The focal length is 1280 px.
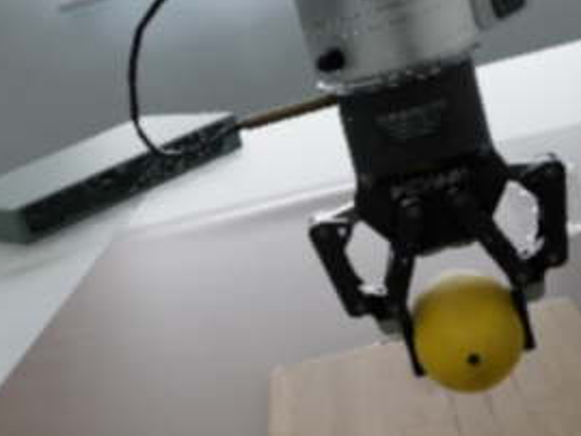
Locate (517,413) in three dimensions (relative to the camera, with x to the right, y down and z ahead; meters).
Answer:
(0.146, 0.127, 0.840)

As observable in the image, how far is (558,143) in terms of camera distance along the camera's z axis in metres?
1.478

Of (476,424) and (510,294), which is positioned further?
(476,424)

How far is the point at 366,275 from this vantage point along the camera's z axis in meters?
1.224

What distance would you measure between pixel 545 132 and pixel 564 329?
24.54 inches

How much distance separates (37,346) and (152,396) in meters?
0.255

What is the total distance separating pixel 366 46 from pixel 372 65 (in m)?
0.010

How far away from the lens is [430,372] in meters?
0.714

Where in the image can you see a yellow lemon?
[450, 327]

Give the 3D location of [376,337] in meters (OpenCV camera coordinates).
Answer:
(0.071, 0.099, 1.067)

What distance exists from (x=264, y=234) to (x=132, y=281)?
0.522 ft

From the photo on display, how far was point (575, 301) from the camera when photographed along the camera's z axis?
1.031 m

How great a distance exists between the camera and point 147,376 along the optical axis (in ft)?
3.676

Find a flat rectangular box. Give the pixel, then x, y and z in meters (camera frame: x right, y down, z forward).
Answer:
(48, 197), at (-0.328, -0.028, 1.720)

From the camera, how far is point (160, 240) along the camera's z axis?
154.6 centimetres

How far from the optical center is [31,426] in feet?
3.544

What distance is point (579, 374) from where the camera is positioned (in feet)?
2.857
